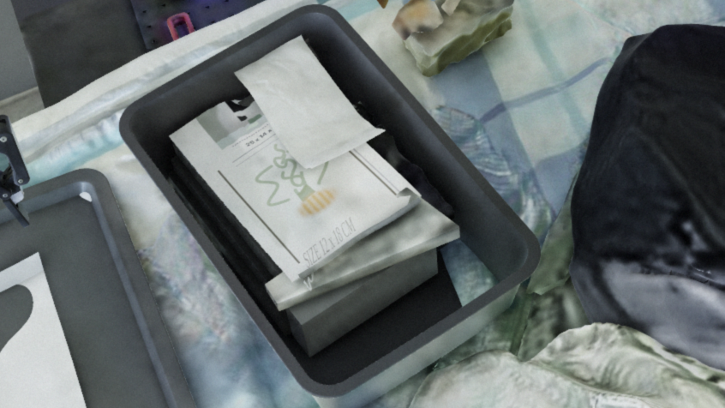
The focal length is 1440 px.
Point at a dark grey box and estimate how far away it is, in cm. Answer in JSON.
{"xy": [364, 365], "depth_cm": 135.2}
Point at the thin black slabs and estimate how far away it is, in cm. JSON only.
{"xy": [260, 270], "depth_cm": 135.0}
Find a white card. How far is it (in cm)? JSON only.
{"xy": [49, 387], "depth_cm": 134.9}
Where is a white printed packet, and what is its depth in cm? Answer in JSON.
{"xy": [276, 189], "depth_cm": 135.8}
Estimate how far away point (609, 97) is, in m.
1.30
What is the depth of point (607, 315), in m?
1.27
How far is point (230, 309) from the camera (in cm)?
139.1
